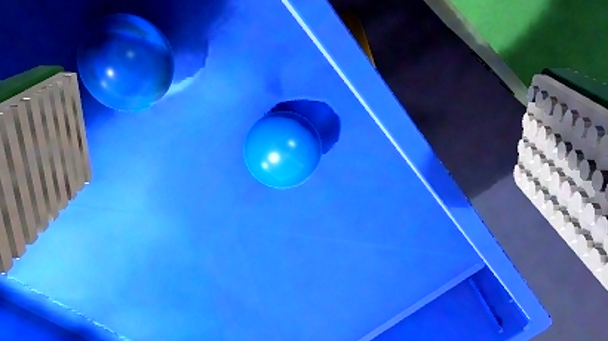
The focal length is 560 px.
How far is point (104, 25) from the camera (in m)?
0.358
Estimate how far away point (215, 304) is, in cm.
59.6
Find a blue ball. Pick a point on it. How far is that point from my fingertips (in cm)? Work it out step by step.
Where the fingertips would meet: pixel (300, 110), depth ≈ 12.1 cm
Blue ball: pixel (278, 153), depth ≈ 42.8 cm
Ahead = object depth - fingertip depth = 42.8 - 12.1 = 30.7 cm
Right of the fingertips ≈ -1.3 cm
Down from the fingertips ≈ -1.3 cm
Total distance = √(ahead² + right² + down²) = √(30.7² + (-1.3)² + (-1.3)²) = 30.8 cm
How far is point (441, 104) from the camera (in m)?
0.933
